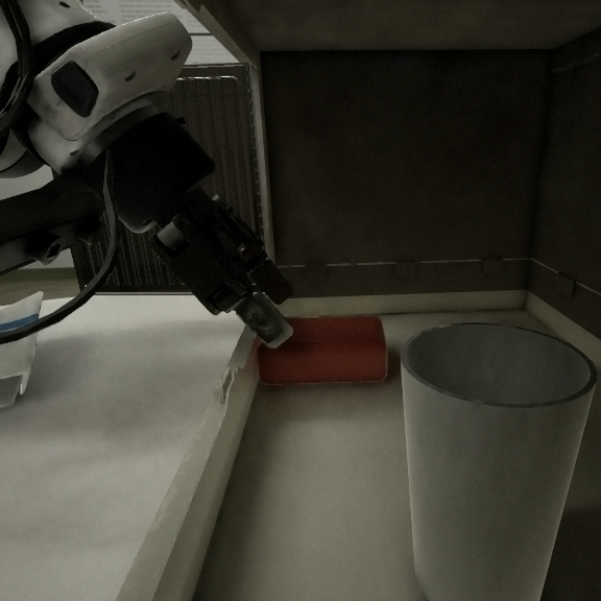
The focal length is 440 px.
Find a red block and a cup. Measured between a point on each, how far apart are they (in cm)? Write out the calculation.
Red block: at (333, 340), depth ≈ 33.4 cm
Cup: at (470, 407), depth ≈ 12.9 cm
Gap in the image plane ≈ 5.2 cm
Depth gap = 33.4 - 12.9 = 20.5 cm
Distance = √(gap in the image plane² + depth gap²) = √(5.2² + 20.5²) = 21.1 cm
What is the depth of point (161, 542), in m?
0.159
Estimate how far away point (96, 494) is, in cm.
24.5
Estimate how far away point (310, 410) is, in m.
0.309
